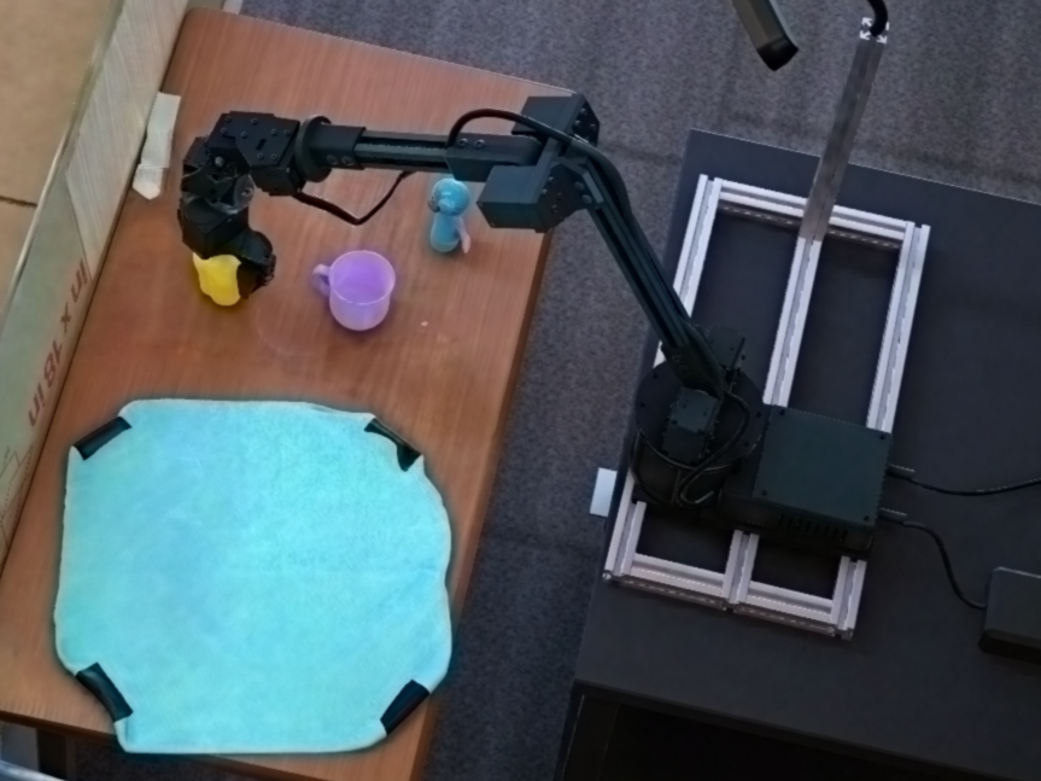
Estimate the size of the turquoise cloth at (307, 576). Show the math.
Actual span ≈ 29.0 cm
Opposite edges: (59, 576), (444, 576)
Apparent span = 444 − 59 = 385 px
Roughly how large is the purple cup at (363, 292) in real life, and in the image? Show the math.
Actual span ≈ 6.1 cm
Opposite edges: (340, 257), (382, 320)
Apparent span = √((382 − 340)² + (320 − 257)²) = 76 px
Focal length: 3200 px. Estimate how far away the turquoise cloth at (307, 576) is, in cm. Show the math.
Distance = focal length × actual span ÷ apparent span = 3200 × 29.0 ÷ 385 = 241.0 cm
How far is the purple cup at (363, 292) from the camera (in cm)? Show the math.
Distance = focal length × actual span ÷ apparent span = 3200 × 6.1 ÷ 76 = 256.8 cm
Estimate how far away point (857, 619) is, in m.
2.45
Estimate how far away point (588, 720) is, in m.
2.48
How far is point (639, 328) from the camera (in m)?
3.39
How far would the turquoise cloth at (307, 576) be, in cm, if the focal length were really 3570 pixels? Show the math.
Distance = focal length × actual span ÷ apparent span = 3570 × 29.0 ÷ 385 = 268.9 cm
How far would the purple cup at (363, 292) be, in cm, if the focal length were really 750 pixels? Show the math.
Distance = focal length × actual span ÷ apparent span = 750 × 6.1 ÷ 76 = 60.2 cm
